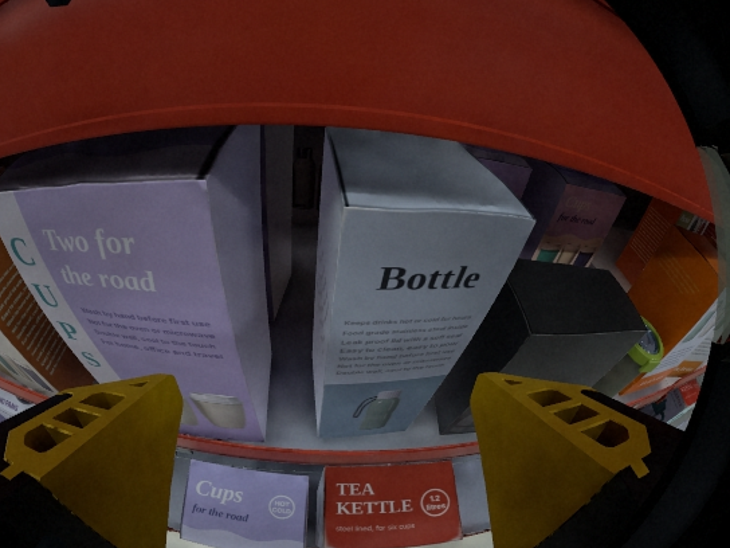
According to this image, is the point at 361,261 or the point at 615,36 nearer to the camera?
the point at 615,36

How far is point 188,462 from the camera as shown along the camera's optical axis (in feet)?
1.568

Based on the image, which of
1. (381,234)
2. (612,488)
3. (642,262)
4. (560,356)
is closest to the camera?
(612,488)

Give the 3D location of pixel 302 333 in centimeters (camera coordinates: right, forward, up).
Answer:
(-7.3, 36.7, -7.1)

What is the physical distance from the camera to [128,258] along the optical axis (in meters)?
0.103

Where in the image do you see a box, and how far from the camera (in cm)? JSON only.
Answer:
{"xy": [408, 239], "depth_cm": 12.4}

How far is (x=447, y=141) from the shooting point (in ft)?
0.617

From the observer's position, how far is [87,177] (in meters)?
0.080

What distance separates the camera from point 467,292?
0.502 ft

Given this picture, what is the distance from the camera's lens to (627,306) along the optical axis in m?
0.211

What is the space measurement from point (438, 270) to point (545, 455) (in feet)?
0.308

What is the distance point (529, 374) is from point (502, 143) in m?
0.207

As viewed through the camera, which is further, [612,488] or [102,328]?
[102,328]

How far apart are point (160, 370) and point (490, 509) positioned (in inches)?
7.34

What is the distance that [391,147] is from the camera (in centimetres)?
16.0

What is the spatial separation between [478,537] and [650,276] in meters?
1.306

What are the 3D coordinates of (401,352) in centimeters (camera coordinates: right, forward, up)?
(2.2, 18.1, -4.6)

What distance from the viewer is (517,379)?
8.5 centimetres
